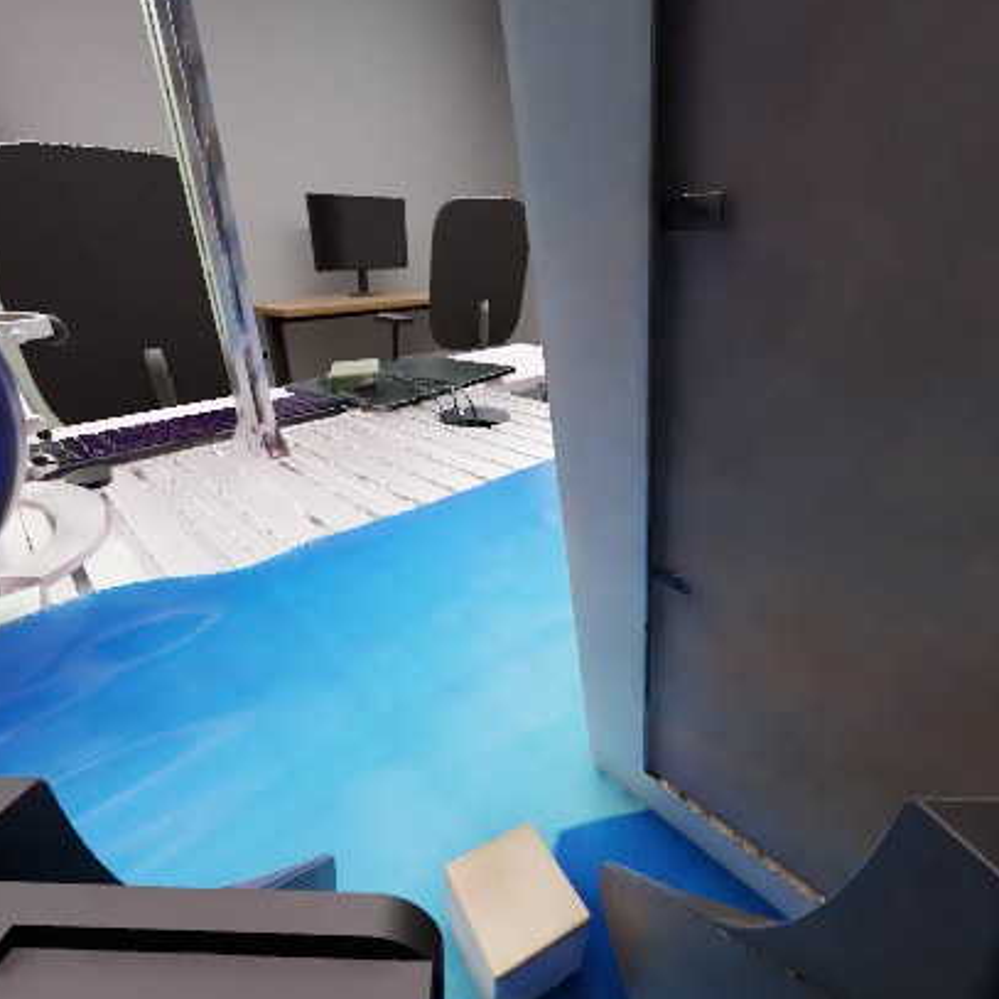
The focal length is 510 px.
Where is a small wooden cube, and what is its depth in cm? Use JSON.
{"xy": [526, 906], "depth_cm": 13.7}
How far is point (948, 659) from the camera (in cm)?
7.9
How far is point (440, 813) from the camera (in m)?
0.190
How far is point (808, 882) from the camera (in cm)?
14.3
